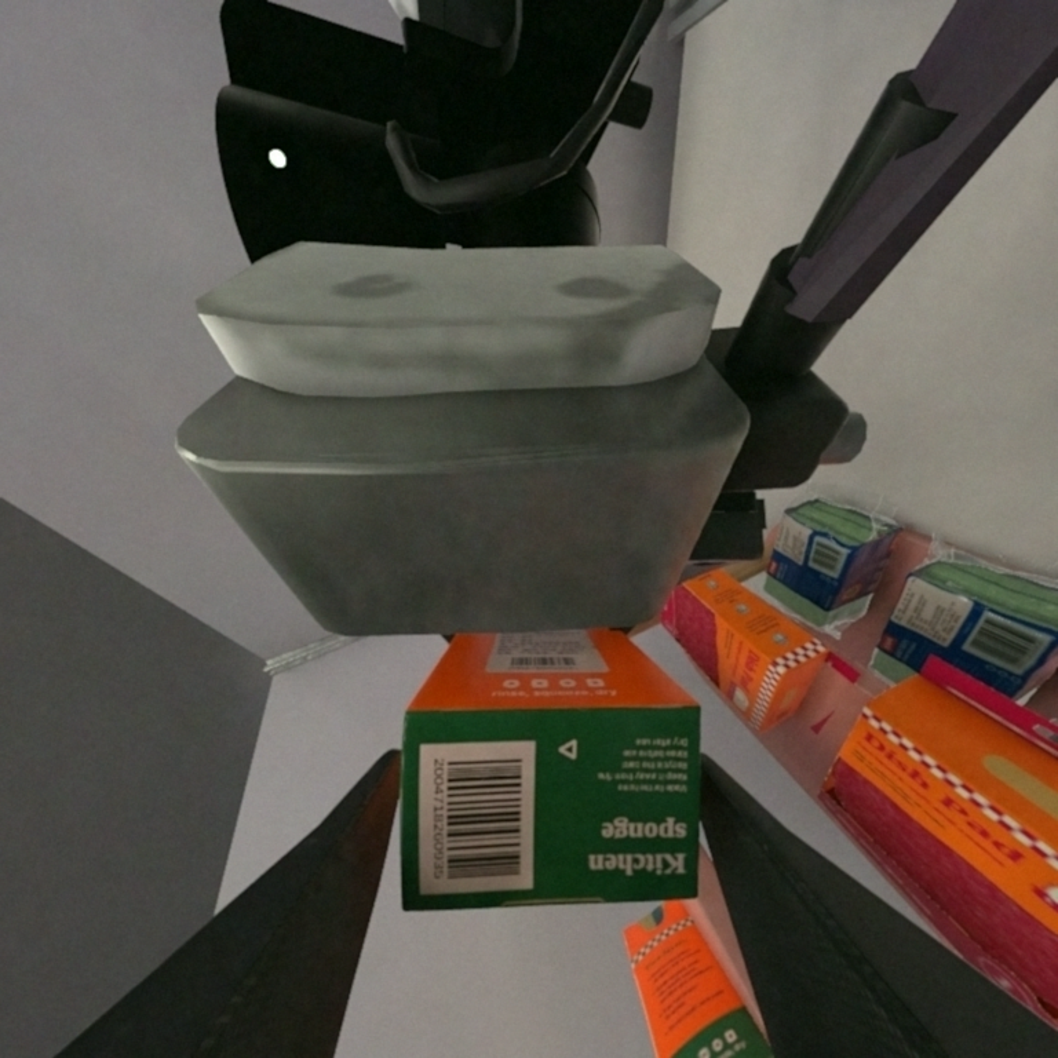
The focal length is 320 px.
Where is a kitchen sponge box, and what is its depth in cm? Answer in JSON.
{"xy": [593, 748], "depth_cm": 7.4}
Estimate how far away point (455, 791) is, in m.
0.07
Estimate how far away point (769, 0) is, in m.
0.28
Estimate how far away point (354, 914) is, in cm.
7.3
